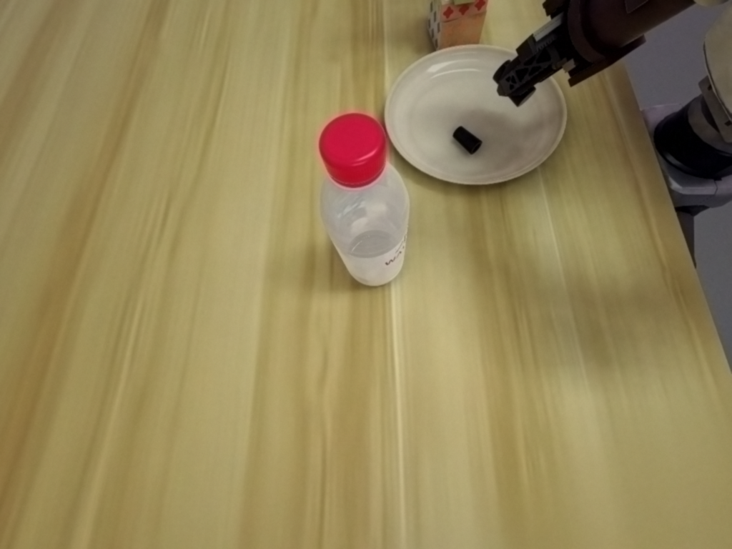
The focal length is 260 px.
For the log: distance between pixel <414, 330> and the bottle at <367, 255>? 11 cm
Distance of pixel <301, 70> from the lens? 37 cm
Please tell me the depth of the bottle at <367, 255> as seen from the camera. 18 cm
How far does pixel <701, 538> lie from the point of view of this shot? 19 cm
